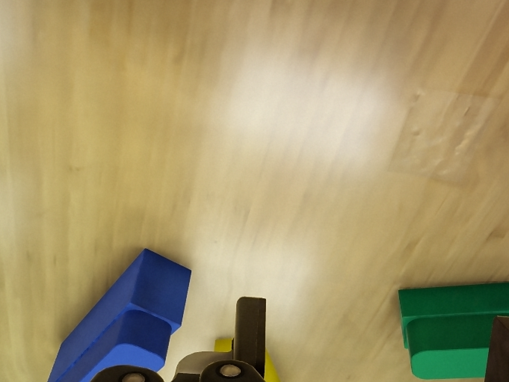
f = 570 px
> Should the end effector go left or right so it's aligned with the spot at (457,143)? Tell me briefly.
I'm going with right.
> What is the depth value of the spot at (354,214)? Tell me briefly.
Depth: 0.292 m.
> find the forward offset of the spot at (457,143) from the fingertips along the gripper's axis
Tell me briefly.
Still 0.108 m.
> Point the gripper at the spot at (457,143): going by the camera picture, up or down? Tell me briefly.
Up from the camera's view.
